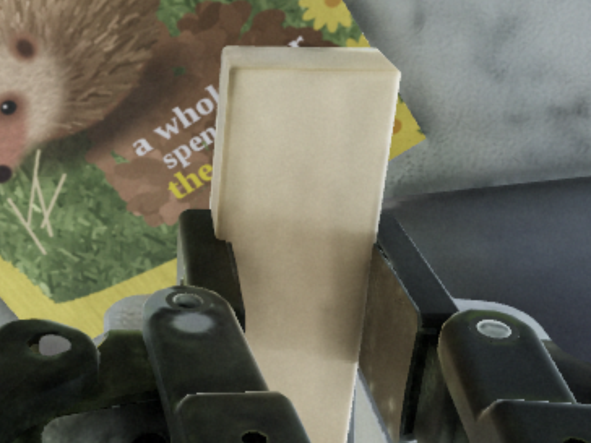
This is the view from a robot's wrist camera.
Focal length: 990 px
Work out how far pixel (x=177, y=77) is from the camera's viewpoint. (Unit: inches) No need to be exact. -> about 11 in
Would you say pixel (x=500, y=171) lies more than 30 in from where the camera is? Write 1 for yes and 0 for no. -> 0
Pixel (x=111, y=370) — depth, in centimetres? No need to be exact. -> about 12 cm
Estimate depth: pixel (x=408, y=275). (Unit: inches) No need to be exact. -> about 6 in
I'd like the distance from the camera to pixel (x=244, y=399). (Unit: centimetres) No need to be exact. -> about 10 cm
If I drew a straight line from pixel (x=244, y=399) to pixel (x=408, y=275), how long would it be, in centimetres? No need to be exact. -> about 5 cm
